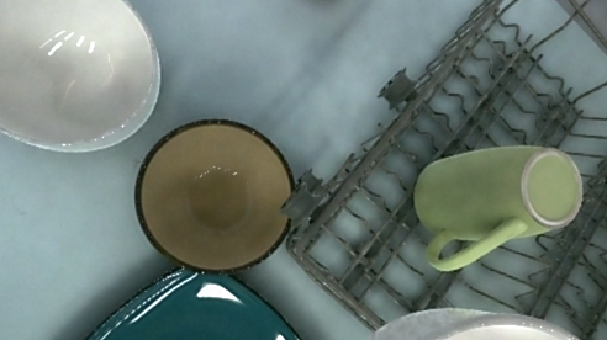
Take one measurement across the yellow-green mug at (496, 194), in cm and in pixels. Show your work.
Real size ~ 7.6 cm
Edges: (483, 149), (509, 238)
Size in pixels = sqrt((509 - 483)**2 + (238 - 149)**2) = 93 px
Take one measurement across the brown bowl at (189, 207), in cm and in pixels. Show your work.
Real size ~ 11.2 cm
Edges: (205, 274), (223, 119)
Size in pixels = sqrt((223 - 205)**2 + (274 - 119)**2) = 156 px
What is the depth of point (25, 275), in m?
0.243
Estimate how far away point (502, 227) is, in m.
0.228
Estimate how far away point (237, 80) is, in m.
0.291
